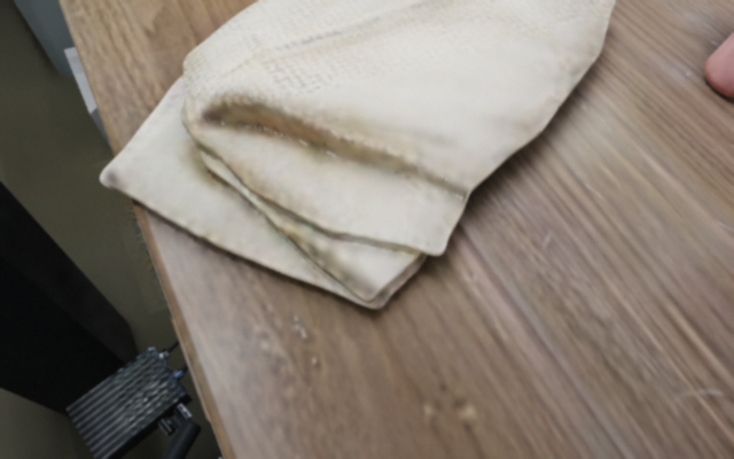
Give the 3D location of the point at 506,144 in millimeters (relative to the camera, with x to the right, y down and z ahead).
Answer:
(54, -33, 187)

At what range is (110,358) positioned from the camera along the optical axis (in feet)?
2.59

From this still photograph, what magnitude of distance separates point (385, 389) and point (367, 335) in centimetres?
1.8

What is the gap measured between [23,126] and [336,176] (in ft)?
4.61

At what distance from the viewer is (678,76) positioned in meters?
0.25

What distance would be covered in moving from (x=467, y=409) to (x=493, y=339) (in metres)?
0.03

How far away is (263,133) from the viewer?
181 mm

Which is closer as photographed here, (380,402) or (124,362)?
(380,402)

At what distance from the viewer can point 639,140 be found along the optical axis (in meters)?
0.22

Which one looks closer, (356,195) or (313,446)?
(313,446)

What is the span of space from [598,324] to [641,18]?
0.20 metres

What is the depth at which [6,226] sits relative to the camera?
1.767 feet

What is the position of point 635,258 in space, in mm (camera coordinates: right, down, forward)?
(105, 11, 187)

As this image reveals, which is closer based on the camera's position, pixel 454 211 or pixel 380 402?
pixel 380 402

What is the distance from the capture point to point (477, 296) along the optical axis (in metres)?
0.17

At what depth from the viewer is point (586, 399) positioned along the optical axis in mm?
156

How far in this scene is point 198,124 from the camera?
0.18 metres
